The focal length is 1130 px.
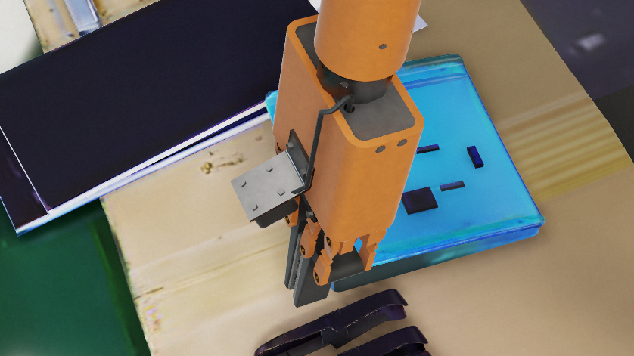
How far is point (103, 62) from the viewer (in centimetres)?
85.0

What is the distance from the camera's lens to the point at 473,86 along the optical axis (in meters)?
0.824

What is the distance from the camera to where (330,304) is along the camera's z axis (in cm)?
74.4

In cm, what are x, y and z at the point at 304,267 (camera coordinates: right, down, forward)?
(-0.7, 5.2, 65.9)

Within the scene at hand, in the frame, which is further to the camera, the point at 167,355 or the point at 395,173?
the point at 167,355

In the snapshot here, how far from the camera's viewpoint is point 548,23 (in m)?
1.834

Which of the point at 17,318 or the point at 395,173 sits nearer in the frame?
the point at 395,173

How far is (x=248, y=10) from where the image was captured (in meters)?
0.876

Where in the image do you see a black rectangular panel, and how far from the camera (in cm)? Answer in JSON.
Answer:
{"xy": [22, 193], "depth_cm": 79.2}

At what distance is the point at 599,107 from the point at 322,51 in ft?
2.627

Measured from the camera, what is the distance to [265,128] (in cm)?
82.1

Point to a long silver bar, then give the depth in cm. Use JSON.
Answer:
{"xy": [82, 4], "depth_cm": 87.4}

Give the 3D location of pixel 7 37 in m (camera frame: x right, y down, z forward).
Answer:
(-0.247, -0.112, 0.887)

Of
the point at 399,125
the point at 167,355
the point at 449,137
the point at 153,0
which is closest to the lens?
the point at 399,125

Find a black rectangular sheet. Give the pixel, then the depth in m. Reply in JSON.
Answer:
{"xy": [100, 137], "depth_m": 0.813}

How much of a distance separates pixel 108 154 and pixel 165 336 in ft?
0.488

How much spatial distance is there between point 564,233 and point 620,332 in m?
0.077

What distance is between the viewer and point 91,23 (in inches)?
34.05

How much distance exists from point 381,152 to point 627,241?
30.4cm

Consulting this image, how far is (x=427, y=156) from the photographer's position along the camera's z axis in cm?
78.4
